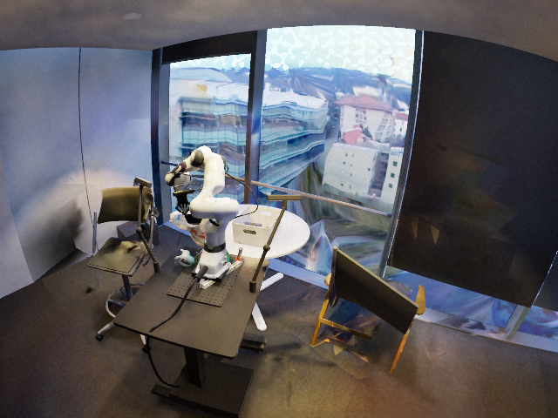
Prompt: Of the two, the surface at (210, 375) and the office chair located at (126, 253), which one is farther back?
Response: The office chair located at (126, 253)

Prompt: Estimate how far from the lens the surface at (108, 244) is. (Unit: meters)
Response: Around 2.01 m

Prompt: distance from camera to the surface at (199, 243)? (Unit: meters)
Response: Around 2.03 m

